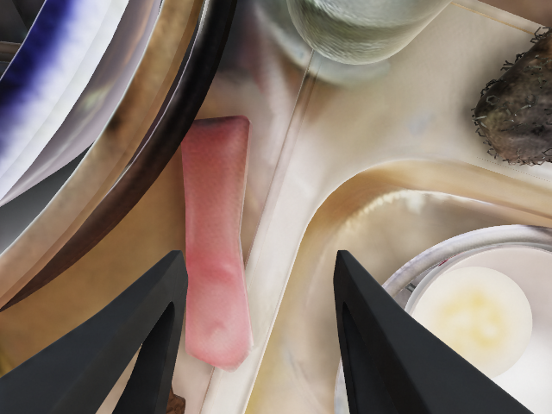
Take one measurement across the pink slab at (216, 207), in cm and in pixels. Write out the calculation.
Real span ≈ 13.0 cm
Endpoints: (216, 117), (217, 367)
Span in pixels = √((217 − 216)² + (367 − 117)²) = 250 px
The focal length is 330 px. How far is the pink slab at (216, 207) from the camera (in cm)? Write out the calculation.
Distance from the camera = focal length × real span / span in pixels = 330 × 13.0 / 250 = 17.2 cm
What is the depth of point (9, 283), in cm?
6.3
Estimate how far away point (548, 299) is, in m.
0.282
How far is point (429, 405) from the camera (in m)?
0.045
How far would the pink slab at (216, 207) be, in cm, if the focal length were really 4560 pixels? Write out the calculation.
Distance from the camera = focal length × real span / span in pixels = 4560 × 13.0 / 250 = 237.1 cm
